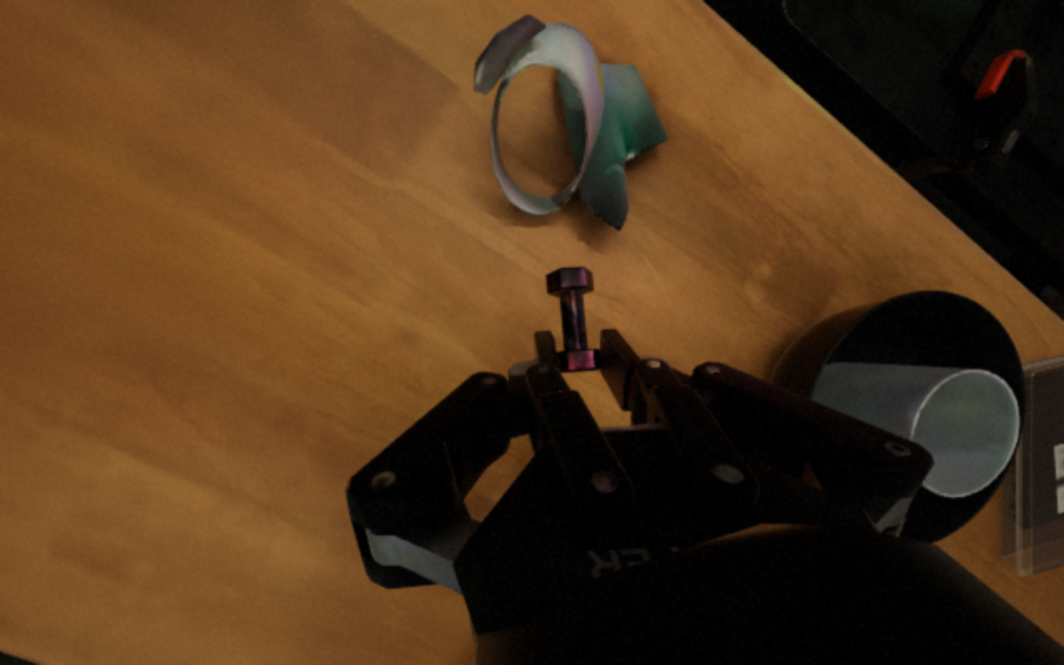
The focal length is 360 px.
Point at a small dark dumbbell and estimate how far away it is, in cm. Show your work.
Location: (571, 298)
Opposite edges: (568, 268), (578, 372)
Size in the image = √((578 - 568)² + (372 - 268)²) = 104 px
Real size ≈ 4.7 cm
Depth = focal length × real size / size in the image = 360 × 4.7 / 104 = 16.3 cm
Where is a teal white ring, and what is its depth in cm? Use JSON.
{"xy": [612, 132], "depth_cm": 22.9}
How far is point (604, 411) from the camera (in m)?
0.272
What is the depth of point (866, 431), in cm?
9.2
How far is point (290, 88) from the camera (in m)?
0.221
